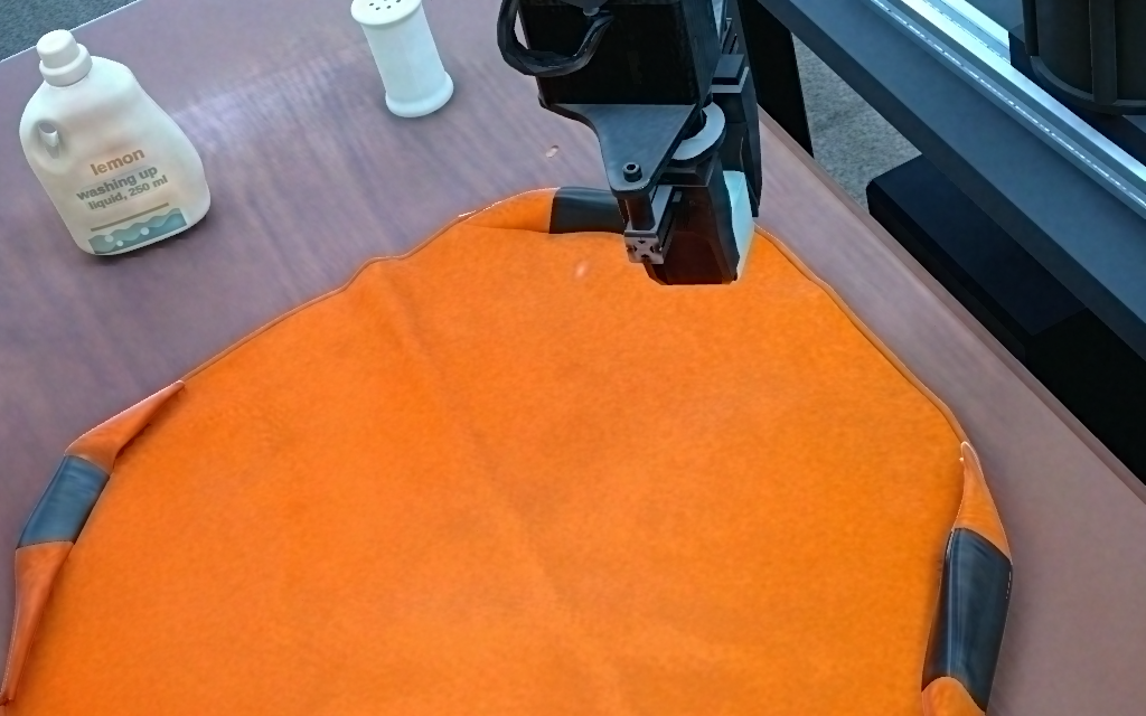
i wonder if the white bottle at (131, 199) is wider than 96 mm no
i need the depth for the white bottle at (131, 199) 750 mm
